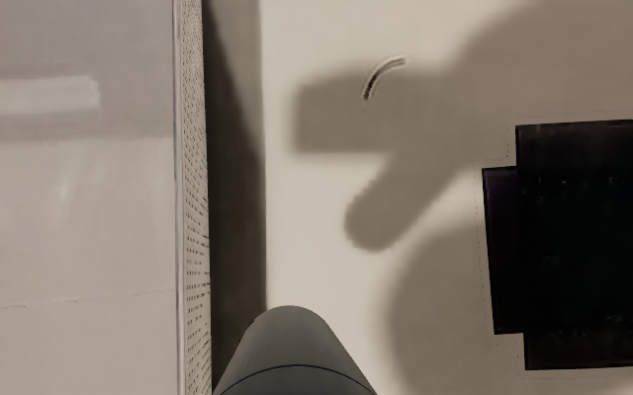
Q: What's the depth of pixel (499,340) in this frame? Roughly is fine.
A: approximately 41 centimetres
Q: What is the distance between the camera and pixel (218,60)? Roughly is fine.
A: approximately 43 centimetres
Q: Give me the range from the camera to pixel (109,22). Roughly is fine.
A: approximately 43 centimetres
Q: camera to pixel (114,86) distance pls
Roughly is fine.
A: approximately 42 centimetres
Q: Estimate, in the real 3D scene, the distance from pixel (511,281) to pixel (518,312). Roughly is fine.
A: approximately 2 centimetres
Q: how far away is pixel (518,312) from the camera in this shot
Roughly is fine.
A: approximately 41 centimetres
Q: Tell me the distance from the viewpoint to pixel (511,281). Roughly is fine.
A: approximately 41 centimetres
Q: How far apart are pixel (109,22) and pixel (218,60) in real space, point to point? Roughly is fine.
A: approximately 7 centimetres
